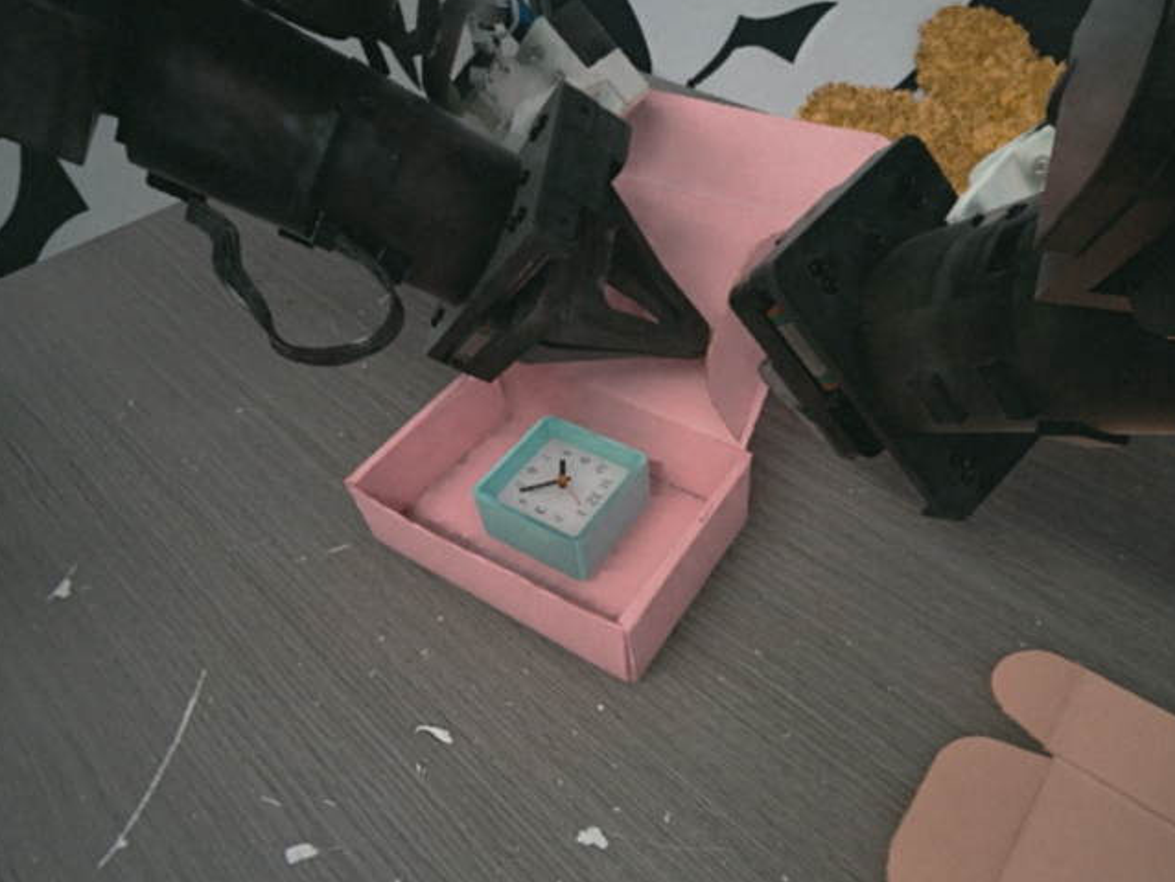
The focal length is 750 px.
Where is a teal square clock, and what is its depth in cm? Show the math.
Location: (592, 475)
Edges: (501, 459), (628, 526)
Apparent span = sqrt((628 - 501)**2 + (526 - 459)**2) = 144 px
Real span ~ 6.7 cm
Depth = focal length * real span / apparent span = 750 * 6.7 / 144 = 34.9 cm
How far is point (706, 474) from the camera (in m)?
0.357
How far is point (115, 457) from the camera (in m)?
0.412
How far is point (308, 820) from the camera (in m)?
0.280
